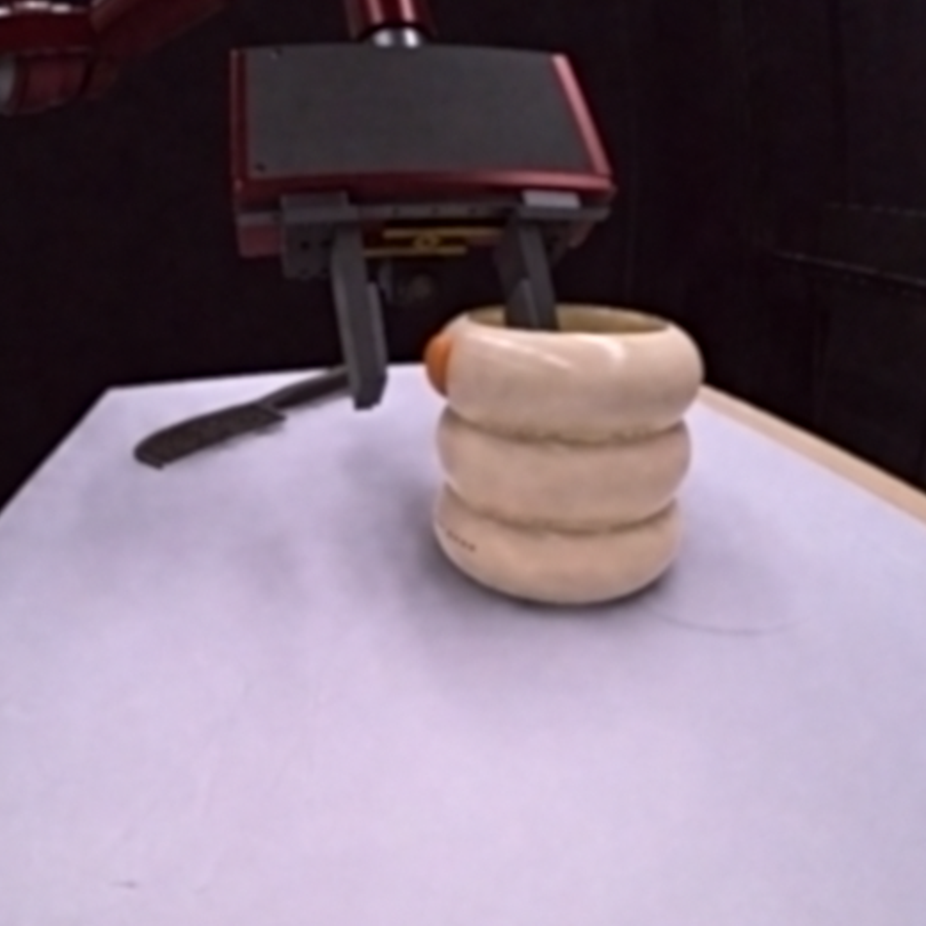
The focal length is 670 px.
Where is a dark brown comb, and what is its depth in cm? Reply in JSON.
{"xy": [153, 448], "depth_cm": 41.1}
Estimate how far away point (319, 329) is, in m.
1.345
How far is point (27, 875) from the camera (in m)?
0.129
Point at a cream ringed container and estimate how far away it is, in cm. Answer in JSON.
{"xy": [555, 429], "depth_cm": 21.0}
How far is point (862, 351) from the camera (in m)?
1.267
